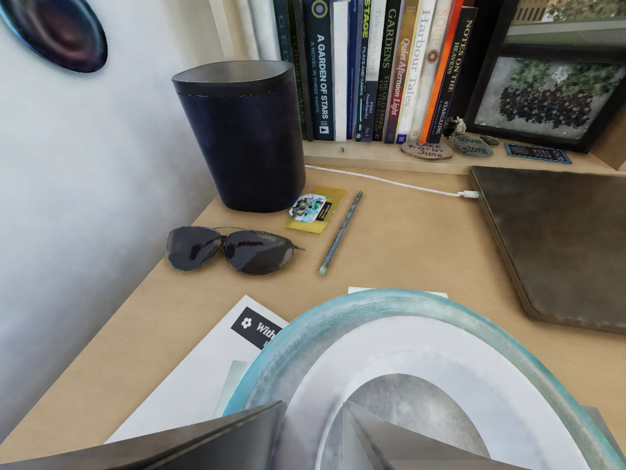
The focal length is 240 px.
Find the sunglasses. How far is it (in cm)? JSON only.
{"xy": [254, 260], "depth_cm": 25.0}
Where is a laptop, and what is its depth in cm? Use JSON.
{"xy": [575, 264], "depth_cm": 23.4}
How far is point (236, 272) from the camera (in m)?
0.25
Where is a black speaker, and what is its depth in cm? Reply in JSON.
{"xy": [222, 106], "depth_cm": 23.4}
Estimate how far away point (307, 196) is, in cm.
34.7
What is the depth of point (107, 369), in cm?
18.7
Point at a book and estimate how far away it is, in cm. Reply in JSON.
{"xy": [377, 131], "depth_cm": 44.2}
